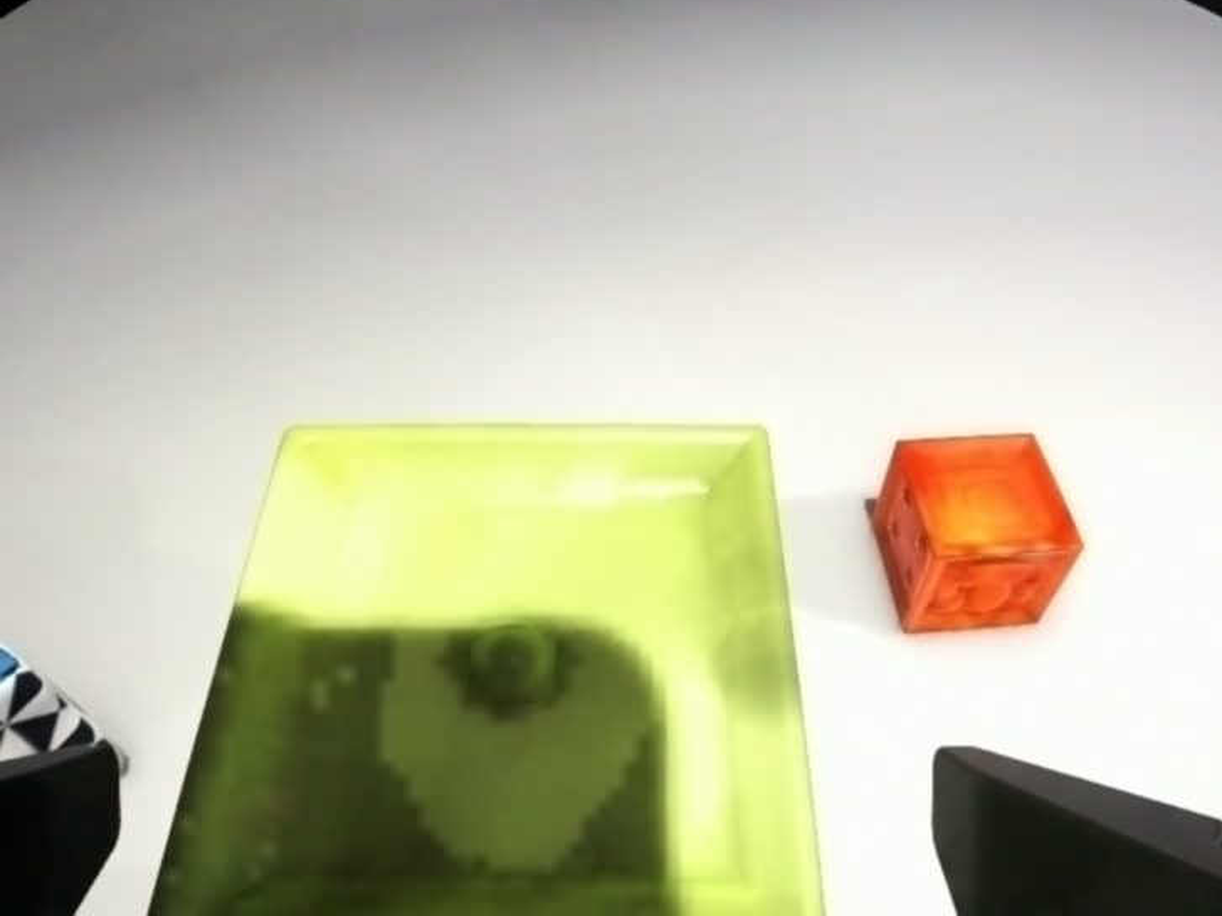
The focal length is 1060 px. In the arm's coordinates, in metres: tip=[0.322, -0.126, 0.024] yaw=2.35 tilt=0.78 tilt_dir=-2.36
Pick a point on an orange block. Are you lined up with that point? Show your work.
Orange block: at (942, 542)
Where the gripper would land if it went straight down: (543, 879)
Offset right in the picture ≈ 0.115 m
Offset up in the picture ≈ 0.166 m
Picture right, in the arm's axes = (cos(yaw), sin(yaw)) = (cos(2.35), sin(2.35)) = (-0.703, 0.711)
Picture up, in the arm's axes = (-sin(yaw), cos(yaw)) = (-0.711, -0.703)
Move = offset right * picture right + offset up * picture up = 0.115 * (-0.703, 0.711) + 0.166 * (-0.711, -0.703) = (-0.199, -0.035) m
Target = tip + move = (0.322, -0.126) + (-0.199, -0.035) = (0.123, -0.161) m
Distance to move = sqrt((-0.199)^2 + (-0.035)^2) = 0.202 m
Lined up (within 0.02 m)? 0.202 >= 0.02, so no
